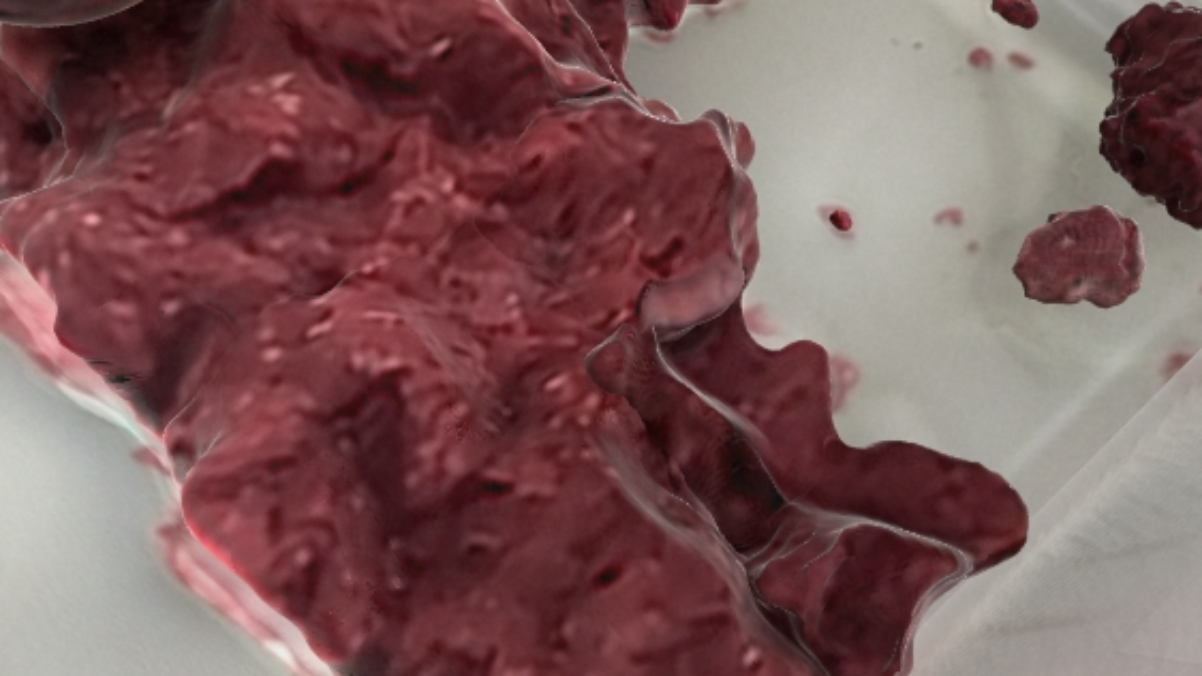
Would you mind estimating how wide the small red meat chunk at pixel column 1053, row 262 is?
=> I'd put it at 1.4 inches.
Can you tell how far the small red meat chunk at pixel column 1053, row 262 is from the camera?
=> The camera is 9.2 inches from the small red meat chunk at pixel column 1053, row 262.
